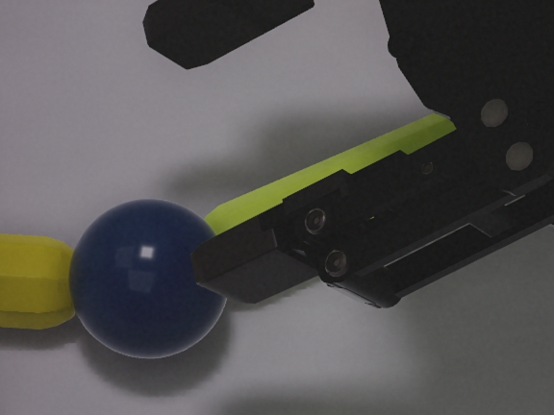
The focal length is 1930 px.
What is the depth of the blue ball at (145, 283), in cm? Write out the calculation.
Real span: about 3.3 cm
Opposite edges: (132, 200), (158, 358)
Span in the image = sqrt((158 - 132)^2 + (358 - 200)^2) = 160 px
Depth = focal length * real span / span in the image = 1930 * 3.3 / 160 = 39.8 cm
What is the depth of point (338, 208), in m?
0.356
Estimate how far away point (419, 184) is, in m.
0.349
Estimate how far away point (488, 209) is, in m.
0.342
